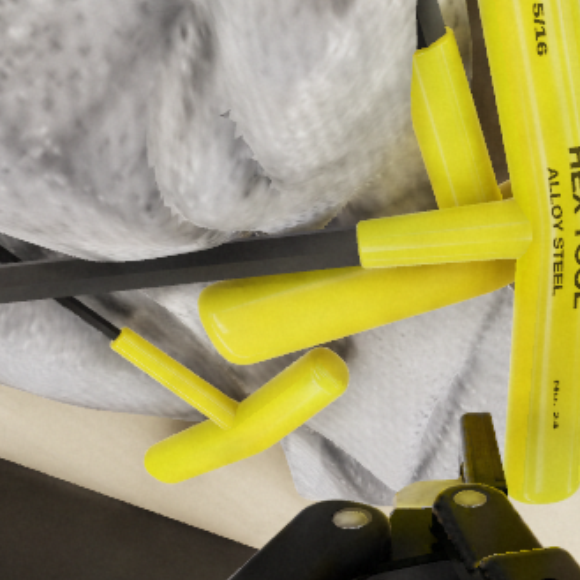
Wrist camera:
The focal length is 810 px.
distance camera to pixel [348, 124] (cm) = 14.9
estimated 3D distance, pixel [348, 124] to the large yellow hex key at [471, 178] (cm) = 3.8
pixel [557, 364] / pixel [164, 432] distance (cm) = 13.8
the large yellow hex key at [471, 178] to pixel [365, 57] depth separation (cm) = 3.1
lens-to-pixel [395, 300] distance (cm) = 18.4
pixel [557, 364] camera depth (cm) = 16.7
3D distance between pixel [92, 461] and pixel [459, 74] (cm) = 17.3
